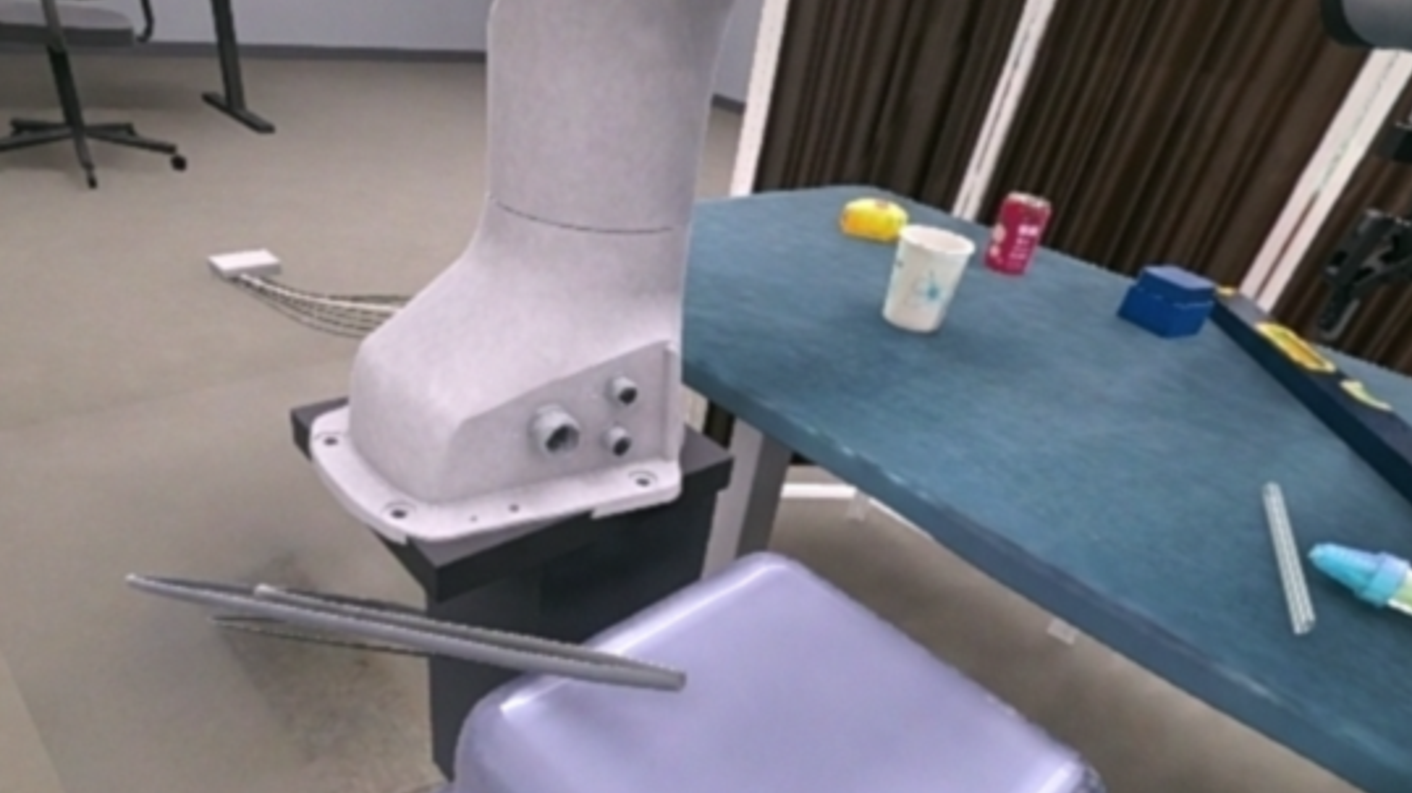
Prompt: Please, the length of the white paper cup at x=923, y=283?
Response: 101 millimeters

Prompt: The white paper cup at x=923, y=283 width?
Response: 57 millimeters

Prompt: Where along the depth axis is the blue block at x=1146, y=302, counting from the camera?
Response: 885 millimeters

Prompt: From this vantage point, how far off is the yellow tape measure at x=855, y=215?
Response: 1022 millimeters

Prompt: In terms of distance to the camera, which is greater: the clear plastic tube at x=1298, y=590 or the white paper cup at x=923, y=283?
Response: the white paper cup

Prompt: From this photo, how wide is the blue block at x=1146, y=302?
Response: 80 millimeters

